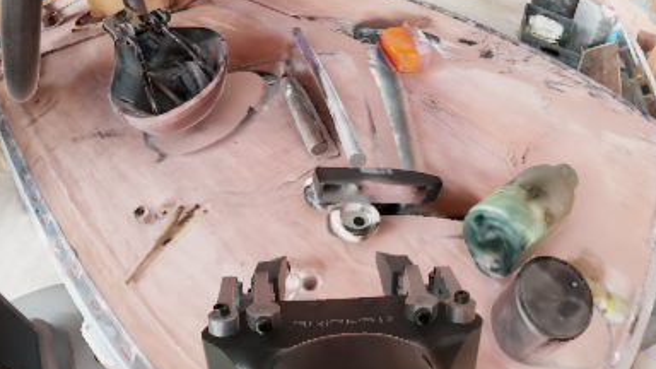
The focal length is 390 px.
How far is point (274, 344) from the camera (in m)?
0.11
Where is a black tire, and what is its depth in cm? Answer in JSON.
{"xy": [12, 21], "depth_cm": 28.1}
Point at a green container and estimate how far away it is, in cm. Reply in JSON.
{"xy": [537, 209], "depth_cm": 26.3}
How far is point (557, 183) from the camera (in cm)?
28.0
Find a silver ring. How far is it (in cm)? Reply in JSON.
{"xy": [349, 224], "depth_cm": 31.8}
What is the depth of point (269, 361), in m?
0.10
